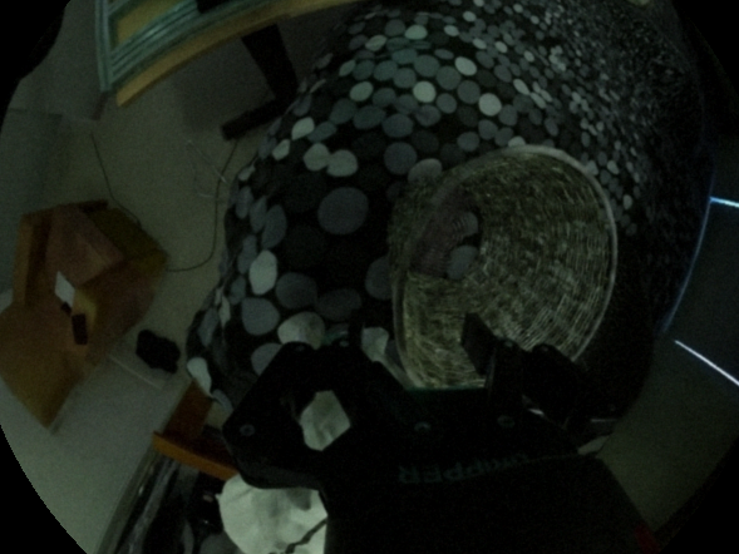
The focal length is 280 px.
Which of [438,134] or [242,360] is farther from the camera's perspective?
[242,360]

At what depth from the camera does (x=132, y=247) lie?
90.7 cm

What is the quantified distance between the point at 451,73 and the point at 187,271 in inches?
53.78

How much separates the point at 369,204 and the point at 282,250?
17.2 centimetres

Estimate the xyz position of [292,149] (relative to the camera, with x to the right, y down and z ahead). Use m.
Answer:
(-0.143, -0.235, 0.465)

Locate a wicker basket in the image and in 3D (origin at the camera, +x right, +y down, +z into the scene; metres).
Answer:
(438,193), at (0.048, -0.058, 0.184)

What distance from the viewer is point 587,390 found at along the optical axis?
79 mm

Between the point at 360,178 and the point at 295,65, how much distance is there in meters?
0.989

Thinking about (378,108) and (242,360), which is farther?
(242,360)

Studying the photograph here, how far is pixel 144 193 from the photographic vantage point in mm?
1031

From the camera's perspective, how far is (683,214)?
22.08 inches

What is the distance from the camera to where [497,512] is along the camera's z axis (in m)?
0.027

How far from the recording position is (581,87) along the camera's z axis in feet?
1.303

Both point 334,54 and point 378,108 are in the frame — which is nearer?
point 378,108

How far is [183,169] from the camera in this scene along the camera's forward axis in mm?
1034

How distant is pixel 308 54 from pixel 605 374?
1582mm

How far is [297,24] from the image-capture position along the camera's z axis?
0.877 metres

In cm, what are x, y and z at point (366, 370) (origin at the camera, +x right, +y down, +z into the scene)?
(-0.1, 3.2, 9.2)
